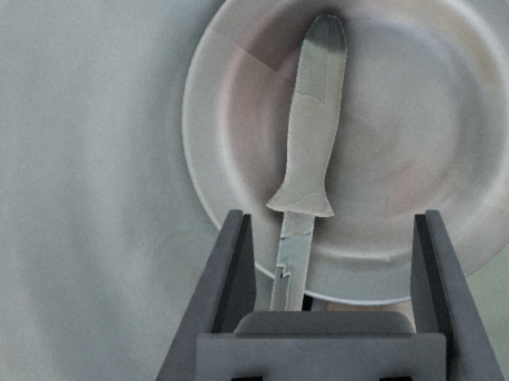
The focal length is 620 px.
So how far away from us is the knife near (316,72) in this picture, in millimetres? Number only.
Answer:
370
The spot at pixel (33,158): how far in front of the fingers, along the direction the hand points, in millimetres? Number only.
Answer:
113
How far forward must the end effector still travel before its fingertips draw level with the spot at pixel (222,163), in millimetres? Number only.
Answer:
178
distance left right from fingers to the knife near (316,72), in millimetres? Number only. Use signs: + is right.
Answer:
-13
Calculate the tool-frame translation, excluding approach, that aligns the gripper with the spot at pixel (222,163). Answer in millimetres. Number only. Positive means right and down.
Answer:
[-69, 55]
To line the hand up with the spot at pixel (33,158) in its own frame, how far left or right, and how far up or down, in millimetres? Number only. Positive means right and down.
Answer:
[-144, 22]
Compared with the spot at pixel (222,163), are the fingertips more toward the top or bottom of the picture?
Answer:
bottom
